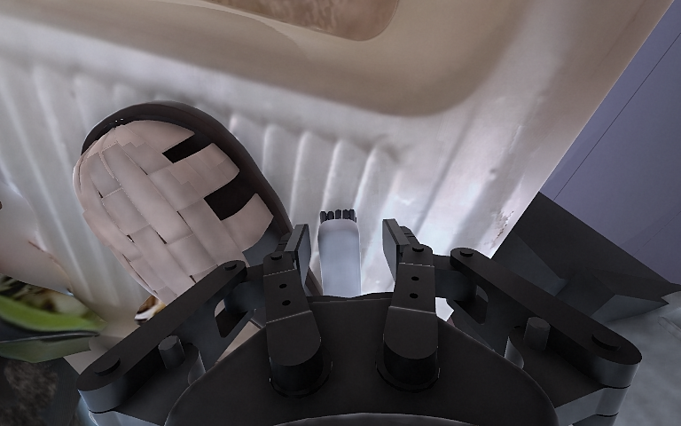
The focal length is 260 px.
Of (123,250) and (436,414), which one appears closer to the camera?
(436,414)

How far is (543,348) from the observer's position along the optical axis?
0.070 metres

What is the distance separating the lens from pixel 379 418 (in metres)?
0.028

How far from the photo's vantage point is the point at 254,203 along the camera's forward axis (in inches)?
5.92

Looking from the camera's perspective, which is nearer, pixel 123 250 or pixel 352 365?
pixel 352 365

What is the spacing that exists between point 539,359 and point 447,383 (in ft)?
0.101

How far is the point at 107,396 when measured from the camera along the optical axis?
61mm

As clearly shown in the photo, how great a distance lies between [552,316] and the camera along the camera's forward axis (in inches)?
2.83

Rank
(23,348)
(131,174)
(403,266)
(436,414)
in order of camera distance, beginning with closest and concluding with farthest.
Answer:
1. (436,414)
2. (403,266)
3. (131,174)
4. (23,348)

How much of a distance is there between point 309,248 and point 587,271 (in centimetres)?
21.0

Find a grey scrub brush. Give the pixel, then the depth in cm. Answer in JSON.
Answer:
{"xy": [346, 281], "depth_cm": 16.9}

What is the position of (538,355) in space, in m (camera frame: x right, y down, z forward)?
(0.053, 0.038, 0.069)

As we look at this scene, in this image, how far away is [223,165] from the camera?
135 millimetres

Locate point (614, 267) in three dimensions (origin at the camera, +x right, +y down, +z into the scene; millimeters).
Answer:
(258, 51, 243)

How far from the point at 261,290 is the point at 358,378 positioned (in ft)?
0.206

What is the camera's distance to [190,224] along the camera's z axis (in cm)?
12.6

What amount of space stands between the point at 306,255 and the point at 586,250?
0.954ft

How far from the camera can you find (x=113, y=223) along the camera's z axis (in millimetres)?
124
